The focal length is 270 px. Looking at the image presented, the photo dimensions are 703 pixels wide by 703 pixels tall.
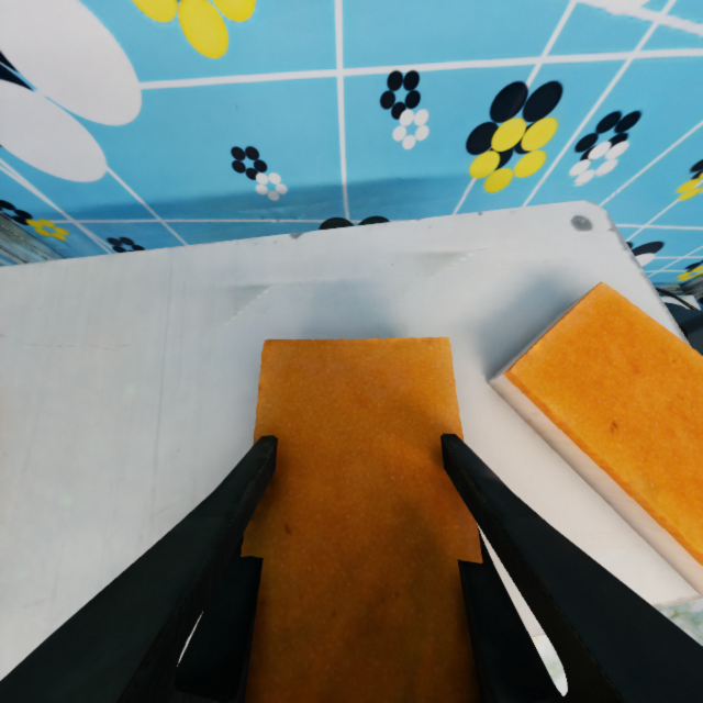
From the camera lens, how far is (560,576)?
0.145 feet

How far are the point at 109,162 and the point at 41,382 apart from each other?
0.297m

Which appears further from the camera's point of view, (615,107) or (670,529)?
(615,107)

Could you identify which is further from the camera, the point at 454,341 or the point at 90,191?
the point at 90,191

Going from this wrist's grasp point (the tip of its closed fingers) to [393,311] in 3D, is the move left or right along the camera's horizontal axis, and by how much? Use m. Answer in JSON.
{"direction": "right", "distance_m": 0.020}

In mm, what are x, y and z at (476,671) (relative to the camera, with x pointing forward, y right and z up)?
(67, 31, -81)

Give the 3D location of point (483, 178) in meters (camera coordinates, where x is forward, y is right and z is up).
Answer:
(0.338, 0.168, 0.220)

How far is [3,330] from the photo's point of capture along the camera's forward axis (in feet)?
0.439

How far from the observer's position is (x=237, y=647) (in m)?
0.066

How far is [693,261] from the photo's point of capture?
0.519 meters

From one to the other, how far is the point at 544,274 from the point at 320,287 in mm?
126

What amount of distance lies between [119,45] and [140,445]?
31.0 cm

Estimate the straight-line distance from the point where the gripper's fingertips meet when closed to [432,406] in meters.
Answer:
0.028

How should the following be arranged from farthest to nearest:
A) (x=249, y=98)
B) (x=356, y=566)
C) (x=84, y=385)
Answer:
(x=249, y=98) > (x=84, y=385) > (x=356, y=566)

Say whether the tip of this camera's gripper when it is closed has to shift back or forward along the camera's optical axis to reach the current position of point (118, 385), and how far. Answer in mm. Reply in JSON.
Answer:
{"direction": "forward", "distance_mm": 29}

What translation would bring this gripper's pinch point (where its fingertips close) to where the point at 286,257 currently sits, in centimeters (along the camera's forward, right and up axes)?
(5.5, -4.0, 8.4)

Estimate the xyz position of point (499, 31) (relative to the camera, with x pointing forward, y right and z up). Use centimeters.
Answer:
(21.6, 12.0, 26.1)

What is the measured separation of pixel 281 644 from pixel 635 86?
480 mm

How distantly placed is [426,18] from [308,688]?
37.8 cm

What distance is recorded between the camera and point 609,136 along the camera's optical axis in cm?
29.9

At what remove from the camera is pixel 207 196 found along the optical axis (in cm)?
33.4

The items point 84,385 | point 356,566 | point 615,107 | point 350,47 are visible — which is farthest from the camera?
point 615,107

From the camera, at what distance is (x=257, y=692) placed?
0.216 ft

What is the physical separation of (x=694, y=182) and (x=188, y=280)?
24.50 inches

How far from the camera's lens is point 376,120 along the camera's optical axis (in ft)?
0.886

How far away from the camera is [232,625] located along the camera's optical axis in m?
0.068
